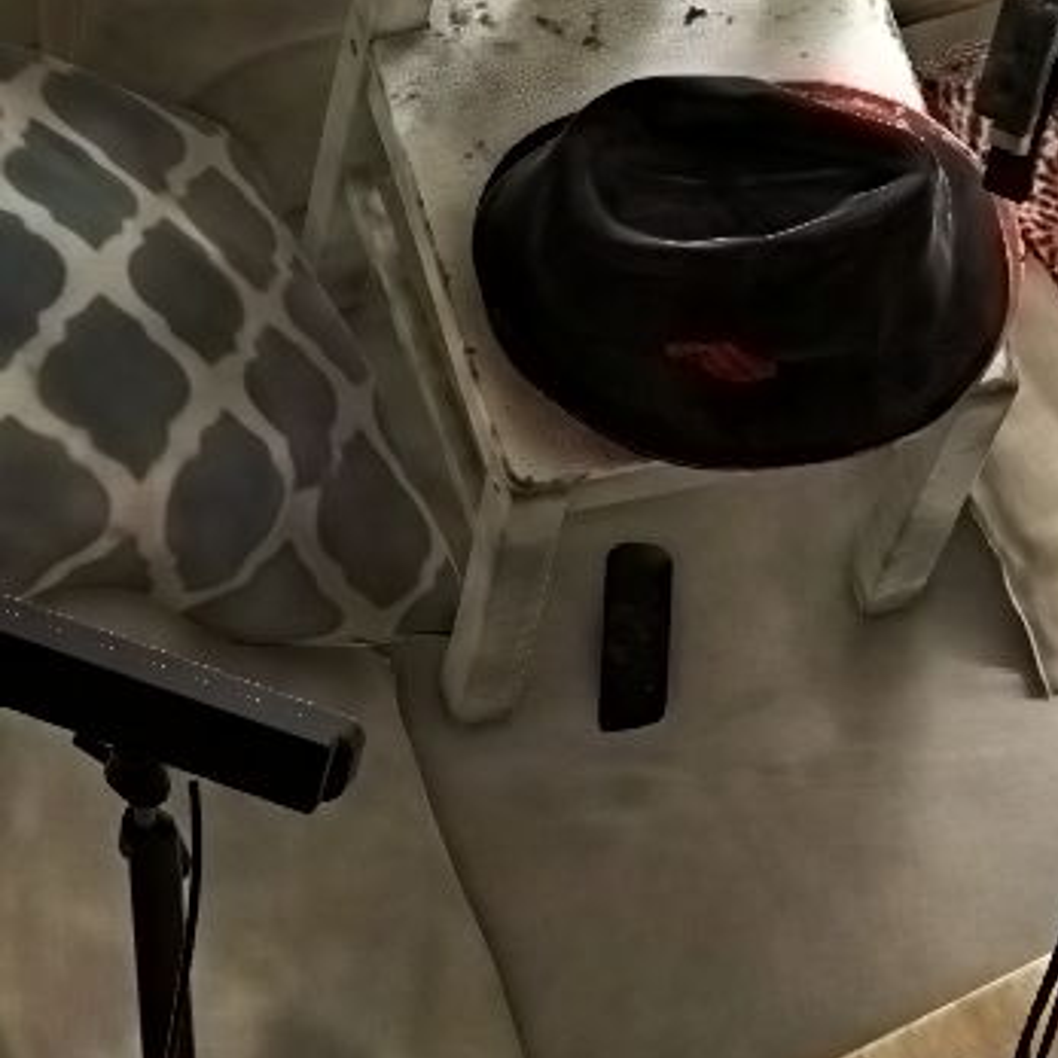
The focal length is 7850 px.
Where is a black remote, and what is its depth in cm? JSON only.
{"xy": [638, 629], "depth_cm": 406.5}
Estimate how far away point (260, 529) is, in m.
3.900
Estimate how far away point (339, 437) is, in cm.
397.1
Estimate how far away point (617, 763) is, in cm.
401.5
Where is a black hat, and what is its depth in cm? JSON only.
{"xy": [885, 227], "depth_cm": 376.1}
